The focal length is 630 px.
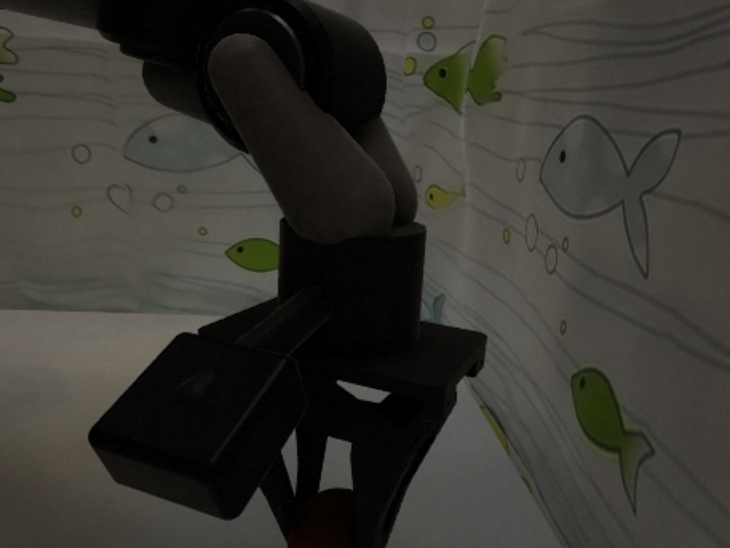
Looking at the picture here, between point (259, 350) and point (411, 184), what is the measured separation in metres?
0.10

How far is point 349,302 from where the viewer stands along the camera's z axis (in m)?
0.22

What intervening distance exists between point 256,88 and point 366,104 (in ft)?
0.16

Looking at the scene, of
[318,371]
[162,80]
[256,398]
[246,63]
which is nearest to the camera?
[256,398]

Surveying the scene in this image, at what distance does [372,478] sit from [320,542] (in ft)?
0.18

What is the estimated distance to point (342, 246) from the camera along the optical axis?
0.22 meters

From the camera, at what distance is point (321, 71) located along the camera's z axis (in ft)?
0.69

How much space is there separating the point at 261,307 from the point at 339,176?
9.2cm

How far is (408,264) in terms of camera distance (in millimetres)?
229

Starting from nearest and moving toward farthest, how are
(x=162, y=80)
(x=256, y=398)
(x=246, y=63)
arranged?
1. (x=256, y=398)
2. (x=246, y=63)
3. (x=162, y=80)

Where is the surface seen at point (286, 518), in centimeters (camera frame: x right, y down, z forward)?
(-3.3, 10.3, 27.0)

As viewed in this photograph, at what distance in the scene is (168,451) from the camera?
0.16 meters

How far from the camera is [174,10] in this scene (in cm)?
23.0

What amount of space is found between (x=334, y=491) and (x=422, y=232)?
0.13 metres

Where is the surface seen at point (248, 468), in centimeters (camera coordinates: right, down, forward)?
(-2.9, 5.0, 16.3)

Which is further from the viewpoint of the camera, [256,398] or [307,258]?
[307,258]

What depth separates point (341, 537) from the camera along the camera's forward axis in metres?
0.26

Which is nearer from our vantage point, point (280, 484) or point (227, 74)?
point (227, 74)

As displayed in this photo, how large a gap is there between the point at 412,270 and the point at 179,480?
111mm

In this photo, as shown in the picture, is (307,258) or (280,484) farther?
(280,484)

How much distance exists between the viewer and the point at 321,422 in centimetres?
23.0

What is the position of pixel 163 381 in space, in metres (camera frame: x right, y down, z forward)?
(-0.055, 0.029, 0.177)

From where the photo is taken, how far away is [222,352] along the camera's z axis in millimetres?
182
